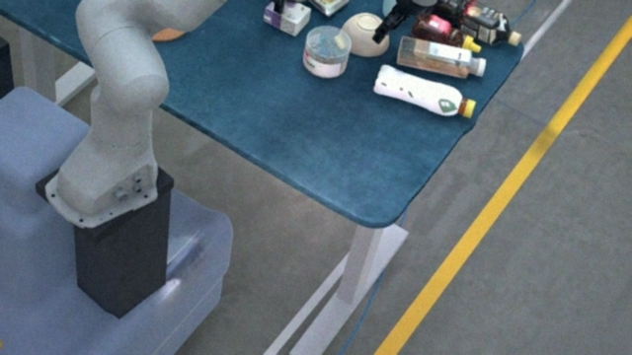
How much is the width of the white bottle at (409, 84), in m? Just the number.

0.06

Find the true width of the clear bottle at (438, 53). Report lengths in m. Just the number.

0.07

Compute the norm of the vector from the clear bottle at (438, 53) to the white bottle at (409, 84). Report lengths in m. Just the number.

0.13

